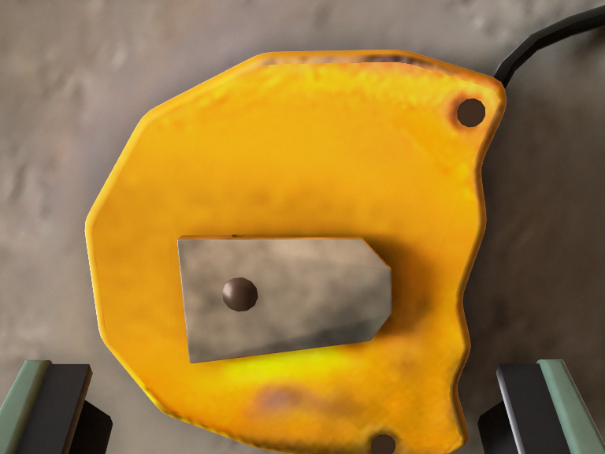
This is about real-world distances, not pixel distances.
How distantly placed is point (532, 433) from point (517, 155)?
57 mm

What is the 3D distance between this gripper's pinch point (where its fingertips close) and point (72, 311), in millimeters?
52

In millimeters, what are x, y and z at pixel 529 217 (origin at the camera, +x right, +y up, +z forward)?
(50, 2, 132)

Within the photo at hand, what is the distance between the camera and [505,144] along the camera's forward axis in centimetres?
12.9

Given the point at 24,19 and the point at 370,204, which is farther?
the point at 24,19

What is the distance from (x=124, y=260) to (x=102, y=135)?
3.9 centimetres

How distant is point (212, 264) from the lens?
99 mm

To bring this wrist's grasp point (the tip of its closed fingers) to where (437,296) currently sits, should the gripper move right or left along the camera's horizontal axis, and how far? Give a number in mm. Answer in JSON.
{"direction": "right", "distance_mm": 25}

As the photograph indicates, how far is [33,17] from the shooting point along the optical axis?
123 mm

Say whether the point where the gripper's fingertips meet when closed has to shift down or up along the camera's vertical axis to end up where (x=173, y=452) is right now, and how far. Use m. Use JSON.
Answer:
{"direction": "down", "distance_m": 0.031}

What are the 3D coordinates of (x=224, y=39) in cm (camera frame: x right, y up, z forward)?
(-1.6, 3.8, 12.4)

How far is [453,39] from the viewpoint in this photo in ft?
0.405

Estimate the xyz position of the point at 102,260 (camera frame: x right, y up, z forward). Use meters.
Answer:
(-0.034, -0.006, 0.103)

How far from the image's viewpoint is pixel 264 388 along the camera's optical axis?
0.108 m

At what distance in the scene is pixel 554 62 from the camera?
0.124 meters

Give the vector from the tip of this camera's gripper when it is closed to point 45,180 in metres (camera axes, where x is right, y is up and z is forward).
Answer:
(-0.054, 0.034, 0.001)

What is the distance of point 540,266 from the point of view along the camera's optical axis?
0.135 metres

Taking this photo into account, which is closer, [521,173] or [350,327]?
[350,327]

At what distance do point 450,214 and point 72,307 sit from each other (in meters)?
0.089

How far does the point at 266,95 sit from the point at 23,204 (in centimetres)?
6.9

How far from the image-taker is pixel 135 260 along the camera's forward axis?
0.102 m

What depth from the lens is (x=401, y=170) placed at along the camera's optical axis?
9.8 cm

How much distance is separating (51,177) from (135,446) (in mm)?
68

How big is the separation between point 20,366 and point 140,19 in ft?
0.277

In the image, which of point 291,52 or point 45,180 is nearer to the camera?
point 291,52
